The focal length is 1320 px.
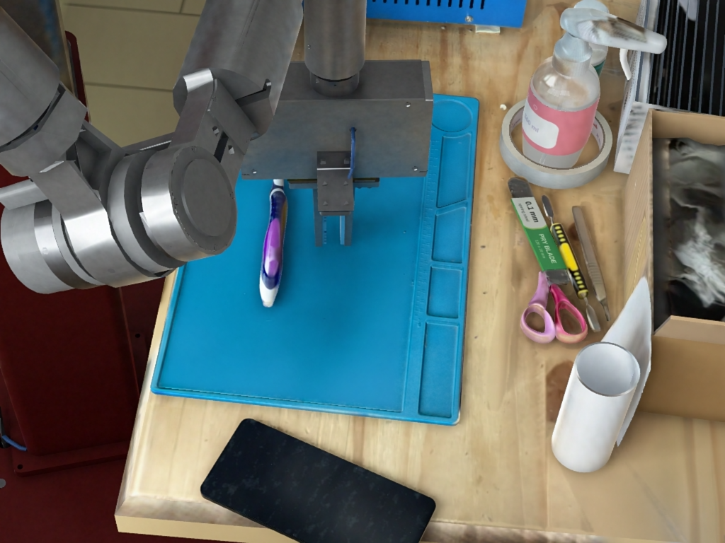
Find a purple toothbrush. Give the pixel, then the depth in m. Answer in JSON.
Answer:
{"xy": [269, 270], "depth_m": 1.090}

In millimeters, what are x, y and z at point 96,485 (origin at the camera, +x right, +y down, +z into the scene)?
(-310, 250, 1541)

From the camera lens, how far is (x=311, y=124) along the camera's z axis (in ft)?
3.21

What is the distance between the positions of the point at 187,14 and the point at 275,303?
1.54 m

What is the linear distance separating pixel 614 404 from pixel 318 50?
0.32 m

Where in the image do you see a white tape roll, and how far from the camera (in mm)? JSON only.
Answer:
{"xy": [601, 126], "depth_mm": 1199}

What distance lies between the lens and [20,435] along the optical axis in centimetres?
156.4

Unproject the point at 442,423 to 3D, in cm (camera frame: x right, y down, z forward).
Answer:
(6.2, 11.8, 102.3)

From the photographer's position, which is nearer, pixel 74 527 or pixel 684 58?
pixel 684 58

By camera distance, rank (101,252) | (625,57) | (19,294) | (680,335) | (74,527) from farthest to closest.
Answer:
(74,527), (19,294), (625,57), (680,335), (101,252)

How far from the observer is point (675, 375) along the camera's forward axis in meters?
0.99

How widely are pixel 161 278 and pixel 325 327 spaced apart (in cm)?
69.3

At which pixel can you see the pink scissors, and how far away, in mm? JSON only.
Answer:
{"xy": [540, 300], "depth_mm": 1092}

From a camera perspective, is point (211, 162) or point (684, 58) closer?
point (211, 162)

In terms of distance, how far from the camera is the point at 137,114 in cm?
235.2

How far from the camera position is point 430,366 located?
3.461ft

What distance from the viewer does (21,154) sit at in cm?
66.3

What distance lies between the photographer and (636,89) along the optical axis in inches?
46.41

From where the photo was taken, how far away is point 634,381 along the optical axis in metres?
0.94

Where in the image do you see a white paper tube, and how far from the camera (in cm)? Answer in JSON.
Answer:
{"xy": [590, 435], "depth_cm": 96.1}

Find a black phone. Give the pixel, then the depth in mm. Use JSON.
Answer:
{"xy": [257, 467], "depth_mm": 990}

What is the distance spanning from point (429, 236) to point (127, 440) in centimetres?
59.2
